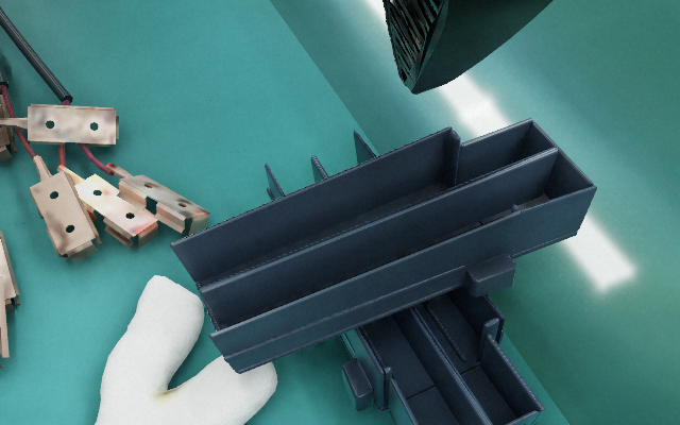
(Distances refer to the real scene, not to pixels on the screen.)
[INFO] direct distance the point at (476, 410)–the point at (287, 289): 7.1 cm
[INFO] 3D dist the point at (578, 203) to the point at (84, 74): 24.7 cm
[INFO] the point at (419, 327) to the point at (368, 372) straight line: 2.2 cm
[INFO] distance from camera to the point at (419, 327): 27.4 cm
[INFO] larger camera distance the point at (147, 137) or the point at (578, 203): the point at (147, 137)
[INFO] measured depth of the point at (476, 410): 25.3 cm
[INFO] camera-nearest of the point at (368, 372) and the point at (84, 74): the point at (368, 372)
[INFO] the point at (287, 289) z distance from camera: 27.1 cm
